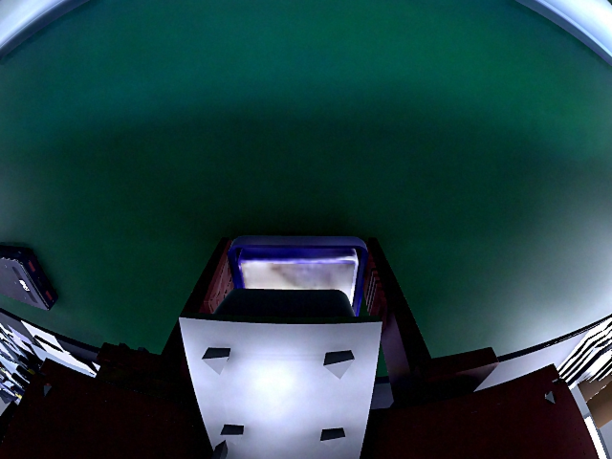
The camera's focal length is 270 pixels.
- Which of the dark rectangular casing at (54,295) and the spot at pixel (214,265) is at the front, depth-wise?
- The spot at pixel (214,265), I think.
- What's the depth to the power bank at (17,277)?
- The power bank at (17,277) sits about 14.7 cm away.
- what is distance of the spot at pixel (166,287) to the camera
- Around 16.7 cm.
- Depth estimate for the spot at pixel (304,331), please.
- I'd say 3.2 cm.
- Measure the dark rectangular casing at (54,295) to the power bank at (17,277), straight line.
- Close to 4.6 cm.
